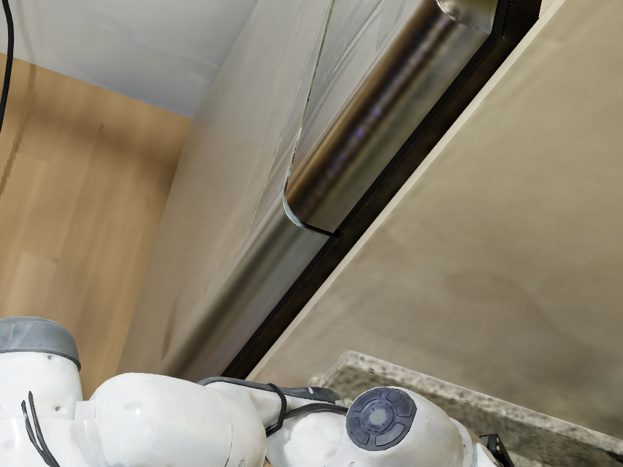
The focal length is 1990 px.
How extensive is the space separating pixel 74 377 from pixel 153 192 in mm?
1862

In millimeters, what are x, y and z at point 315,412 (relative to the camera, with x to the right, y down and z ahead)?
(4, 182, 2018)

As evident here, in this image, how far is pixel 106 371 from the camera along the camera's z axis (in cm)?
345.1

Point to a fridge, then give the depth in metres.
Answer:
[389, 88], 1.959 metres

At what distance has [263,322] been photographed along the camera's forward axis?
2.519 m

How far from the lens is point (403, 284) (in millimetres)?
2264

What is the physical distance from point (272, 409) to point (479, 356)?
0.481 metres

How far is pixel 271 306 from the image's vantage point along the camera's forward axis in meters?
2.457

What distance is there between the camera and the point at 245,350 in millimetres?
2609

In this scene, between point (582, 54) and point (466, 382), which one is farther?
point (466, 382)

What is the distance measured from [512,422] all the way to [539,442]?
6.2cm

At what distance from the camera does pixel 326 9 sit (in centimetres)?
241.4

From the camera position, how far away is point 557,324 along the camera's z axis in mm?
2267

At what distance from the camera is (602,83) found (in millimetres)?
1815

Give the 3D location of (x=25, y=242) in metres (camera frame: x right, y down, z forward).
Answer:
(-0.503, 0.016, 3.500)

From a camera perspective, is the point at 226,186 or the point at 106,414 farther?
the point at 226,186

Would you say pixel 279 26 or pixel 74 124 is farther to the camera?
pixel 74 124

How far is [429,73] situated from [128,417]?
1.500 feet
